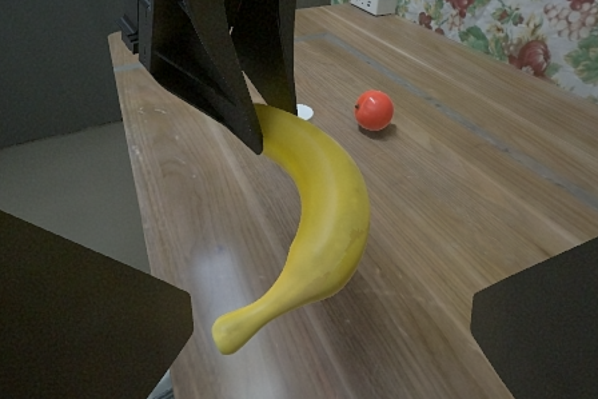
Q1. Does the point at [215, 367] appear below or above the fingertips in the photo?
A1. Below.

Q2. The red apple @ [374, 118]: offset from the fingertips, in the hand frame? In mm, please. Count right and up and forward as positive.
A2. (+56, +57, +356)

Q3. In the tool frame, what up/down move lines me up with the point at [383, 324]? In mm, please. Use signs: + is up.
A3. -119

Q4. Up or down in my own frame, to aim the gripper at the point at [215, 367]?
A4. down

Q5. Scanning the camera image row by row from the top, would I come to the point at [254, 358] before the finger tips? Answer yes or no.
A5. No.

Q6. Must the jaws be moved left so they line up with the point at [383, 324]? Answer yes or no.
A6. No.

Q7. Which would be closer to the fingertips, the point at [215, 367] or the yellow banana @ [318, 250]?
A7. yellow banana

